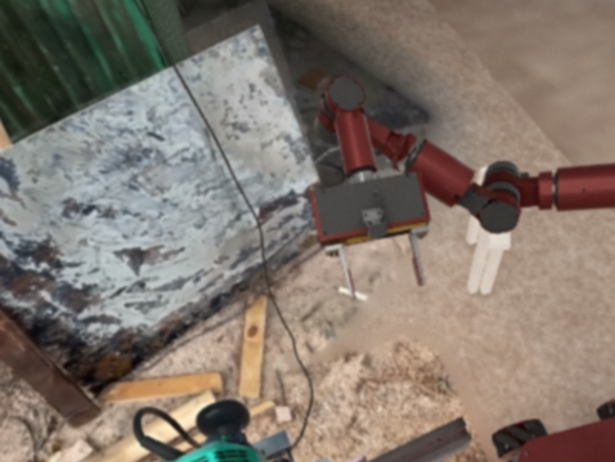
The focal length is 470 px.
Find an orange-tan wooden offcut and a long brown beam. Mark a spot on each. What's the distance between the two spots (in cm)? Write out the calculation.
Orange-tan wooden offcut: pixel (161, 387), depth: about 177.5 cm
Long brown beam: pixel (417, 455), depth: about 73.7 cm
Offset in the image plane: about 87.7 cm
Depth offset = 177.5 - 73.7 = 103.8 cm
Distance = sqrt(offset in the image plane^2 + depth offset^2) = sqrt(87.7^2 + 103.8^2) = 135.9 cm
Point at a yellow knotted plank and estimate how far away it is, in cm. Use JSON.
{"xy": [250, 343], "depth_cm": 187.5}
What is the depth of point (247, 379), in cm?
179.2
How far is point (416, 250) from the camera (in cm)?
65.9
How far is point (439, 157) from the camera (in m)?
0.73
